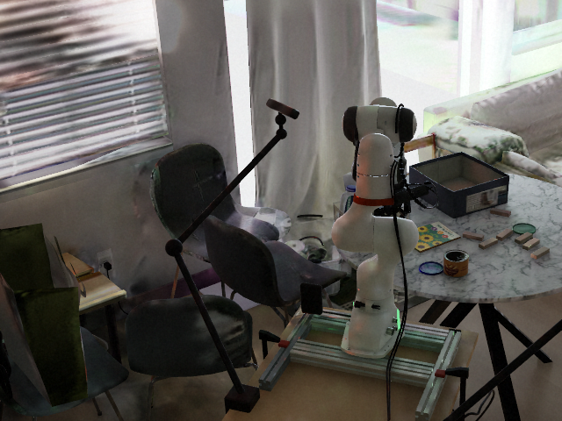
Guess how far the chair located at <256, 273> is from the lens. around 3.49 m
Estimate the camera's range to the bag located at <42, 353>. around 2.95 m
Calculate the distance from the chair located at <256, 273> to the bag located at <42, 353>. around 0.90 m
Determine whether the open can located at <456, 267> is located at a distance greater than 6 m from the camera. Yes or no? no
